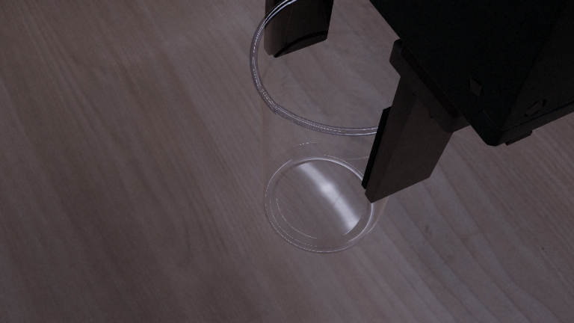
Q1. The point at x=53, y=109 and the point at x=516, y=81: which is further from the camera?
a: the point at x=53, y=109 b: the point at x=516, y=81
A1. a

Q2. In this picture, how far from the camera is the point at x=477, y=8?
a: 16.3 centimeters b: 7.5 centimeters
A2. a

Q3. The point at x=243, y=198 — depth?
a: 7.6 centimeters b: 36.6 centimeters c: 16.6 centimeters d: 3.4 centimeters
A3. b

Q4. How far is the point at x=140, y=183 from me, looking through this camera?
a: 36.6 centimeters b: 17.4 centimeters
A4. a

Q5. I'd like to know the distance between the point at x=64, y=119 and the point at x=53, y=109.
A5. 0.8 centimeters.

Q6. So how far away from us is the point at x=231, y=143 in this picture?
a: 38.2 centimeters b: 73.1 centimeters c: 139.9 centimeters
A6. a

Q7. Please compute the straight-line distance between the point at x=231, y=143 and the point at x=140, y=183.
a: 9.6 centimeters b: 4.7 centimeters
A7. b

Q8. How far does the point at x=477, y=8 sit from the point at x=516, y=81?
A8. 1.7 centimeters.

